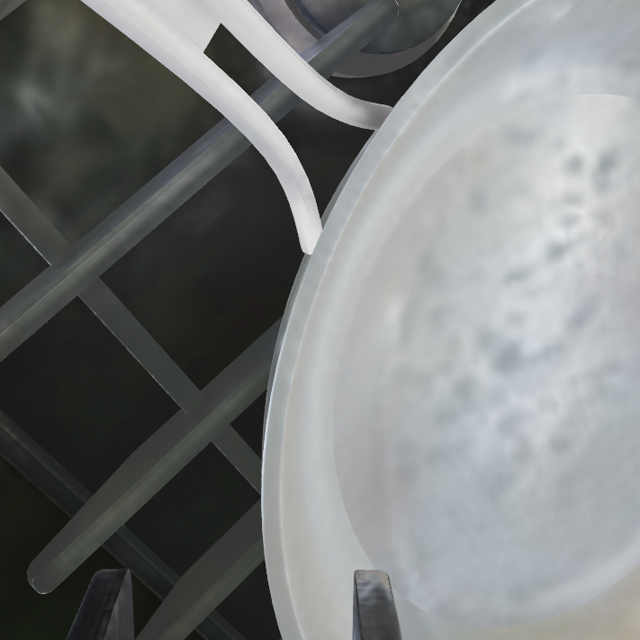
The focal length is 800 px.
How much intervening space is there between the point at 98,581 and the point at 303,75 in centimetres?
10.1

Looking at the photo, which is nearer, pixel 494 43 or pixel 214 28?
pixel 214 28

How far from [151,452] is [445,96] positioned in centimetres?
12.8

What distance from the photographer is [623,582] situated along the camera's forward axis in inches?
12.47

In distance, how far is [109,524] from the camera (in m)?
0.214

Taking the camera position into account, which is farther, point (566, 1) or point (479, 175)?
point (479, 175)

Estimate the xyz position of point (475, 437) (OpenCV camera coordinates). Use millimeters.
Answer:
(51, 39, 264)

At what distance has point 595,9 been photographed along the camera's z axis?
233 millimetres

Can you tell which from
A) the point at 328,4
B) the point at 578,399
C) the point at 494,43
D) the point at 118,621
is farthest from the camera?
the point at 578,399

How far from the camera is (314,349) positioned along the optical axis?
0.226 m

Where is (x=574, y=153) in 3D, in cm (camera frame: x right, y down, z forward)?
(8.1, -5.3, 25.8)

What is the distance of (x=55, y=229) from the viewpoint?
196 millimetres

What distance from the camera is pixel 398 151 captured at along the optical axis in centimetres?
22.1

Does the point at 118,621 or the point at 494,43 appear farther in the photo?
the point at 494,43

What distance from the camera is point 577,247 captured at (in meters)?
0.267

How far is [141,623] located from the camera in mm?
257

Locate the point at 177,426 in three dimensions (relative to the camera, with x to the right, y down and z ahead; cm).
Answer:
(-4.1, 3.0, 22.7)

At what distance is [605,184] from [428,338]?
81 mm

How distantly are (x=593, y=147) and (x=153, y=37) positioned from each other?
17.4cm

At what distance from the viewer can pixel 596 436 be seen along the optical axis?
29.1 cm

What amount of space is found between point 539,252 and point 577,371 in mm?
48

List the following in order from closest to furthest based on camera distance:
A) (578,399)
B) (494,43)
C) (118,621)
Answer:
(118,621)
(494,43)
(578,399)

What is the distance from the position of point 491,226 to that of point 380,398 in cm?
6.3
